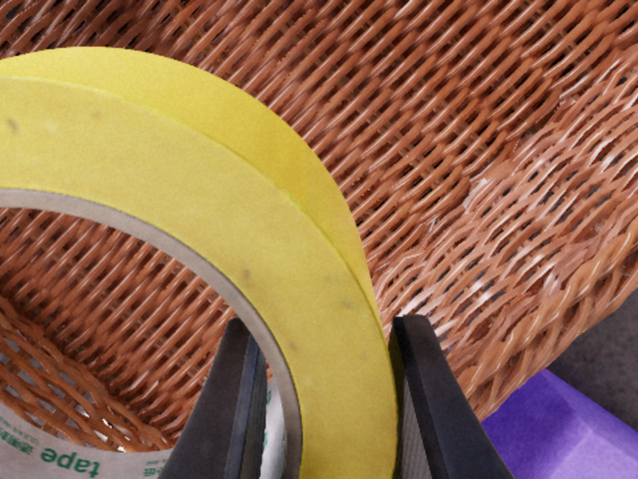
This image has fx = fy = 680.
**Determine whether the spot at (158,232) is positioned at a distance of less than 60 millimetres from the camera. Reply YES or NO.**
NO

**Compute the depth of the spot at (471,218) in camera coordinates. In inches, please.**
8.9 inches

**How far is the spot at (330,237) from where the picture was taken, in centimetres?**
9.4 centimetres

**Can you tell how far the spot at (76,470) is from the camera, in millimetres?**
150 millimetres

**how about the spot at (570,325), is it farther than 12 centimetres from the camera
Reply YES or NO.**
YES

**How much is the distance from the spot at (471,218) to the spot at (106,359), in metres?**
0.136 metres

